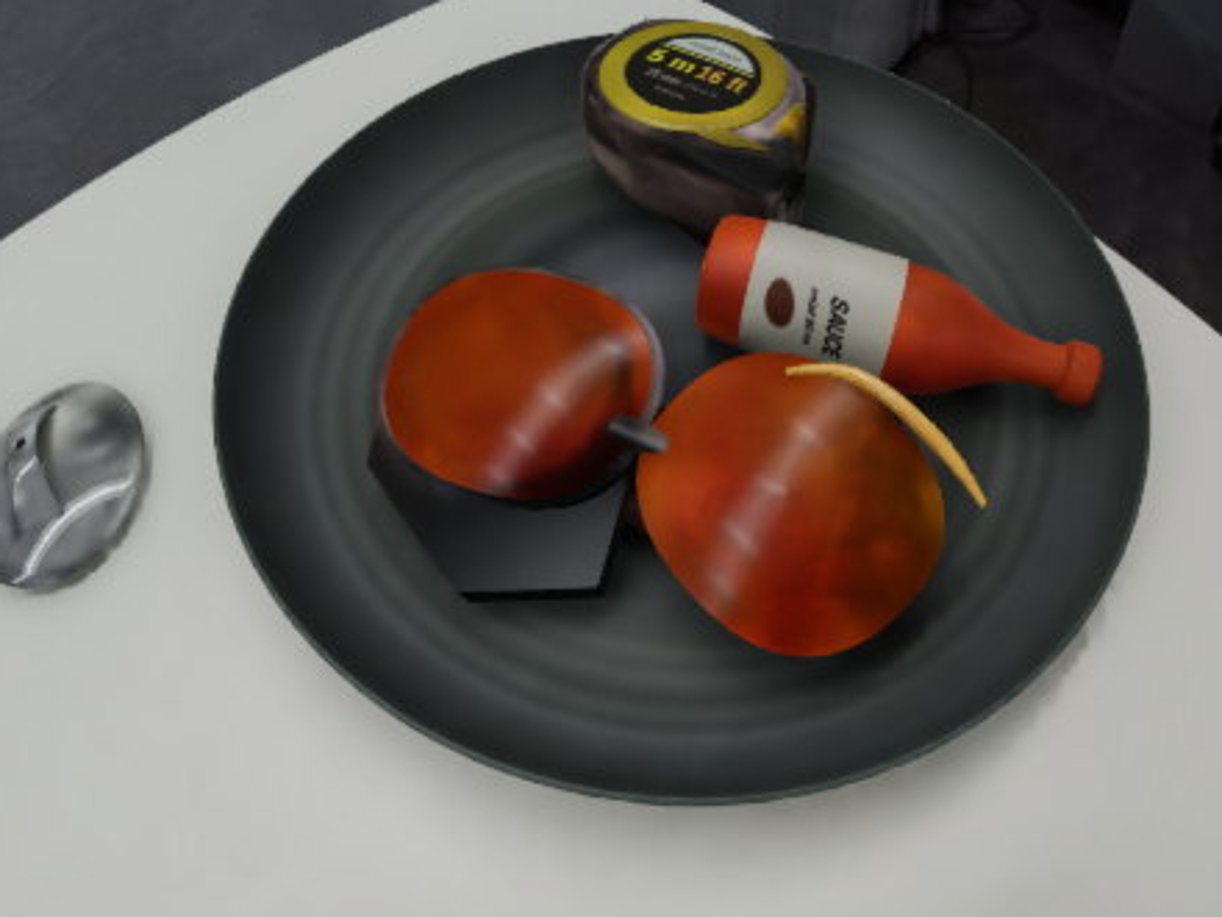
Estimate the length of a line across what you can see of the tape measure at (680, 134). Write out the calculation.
Real size ≈ 7.2 cm
Endpoints: (586, 134), (813, 134)
Size in pixels = 813 - 586 = 227 px
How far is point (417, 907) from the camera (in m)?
0.15
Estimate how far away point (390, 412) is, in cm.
20.1
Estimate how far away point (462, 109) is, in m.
0.27
